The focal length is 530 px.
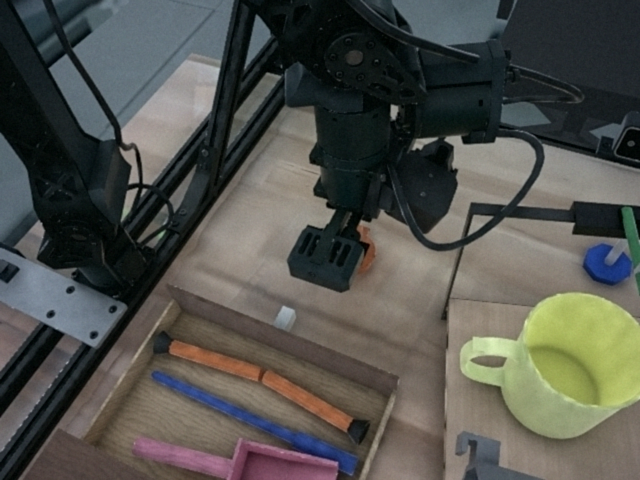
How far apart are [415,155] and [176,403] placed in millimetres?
310

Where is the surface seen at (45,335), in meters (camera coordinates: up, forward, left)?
(-0.094, 0.526, 0.271)

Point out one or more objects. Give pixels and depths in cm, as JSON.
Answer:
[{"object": "yellow green mug", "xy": [555, 393], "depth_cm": 34.9}, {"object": "scoop", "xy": [245, 467], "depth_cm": 45.4}, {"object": "blue disc-ended rod", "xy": [597, 262], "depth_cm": 54.2}, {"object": "stick", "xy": [347, 423], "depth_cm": 45.5}]

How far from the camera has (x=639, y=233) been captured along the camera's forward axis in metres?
0.360

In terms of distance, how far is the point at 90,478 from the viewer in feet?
1.345

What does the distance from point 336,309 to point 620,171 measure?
1.216 feet

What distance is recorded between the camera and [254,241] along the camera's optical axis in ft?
1.957

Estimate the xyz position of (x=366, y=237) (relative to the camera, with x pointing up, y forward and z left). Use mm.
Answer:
(3, 562, -49)

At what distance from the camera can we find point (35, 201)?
0.416 metres

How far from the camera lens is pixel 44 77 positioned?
14.56 inches

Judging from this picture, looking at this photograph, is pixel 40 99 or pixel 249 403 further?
pixel 249 403

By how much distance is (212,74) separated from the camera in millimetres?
763

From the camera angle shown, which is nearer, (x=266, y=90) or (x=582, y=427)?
(x=582, y=427)

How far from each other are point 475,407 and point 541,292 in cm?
16.2

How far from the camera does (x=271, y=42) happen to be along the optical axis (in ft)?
2.511

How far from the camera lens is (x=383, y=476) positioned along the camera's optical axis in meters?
0.453

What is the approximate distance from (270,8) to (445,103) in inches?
5.27

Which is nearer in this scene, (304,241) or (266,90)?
(304,241)
